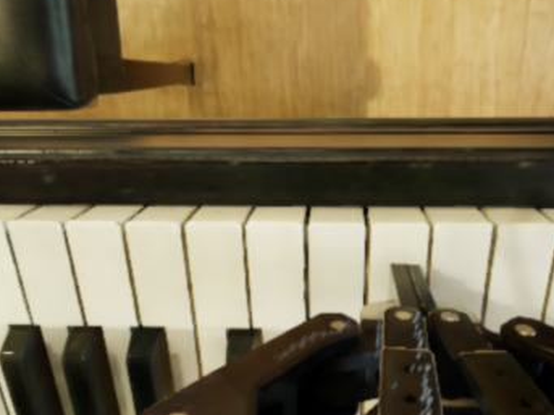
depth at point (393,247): 6.4 in
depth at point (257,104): 35.5 in
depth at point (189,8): 34.2 in
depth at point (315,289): 6.8 in
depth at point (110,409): 8.3 in
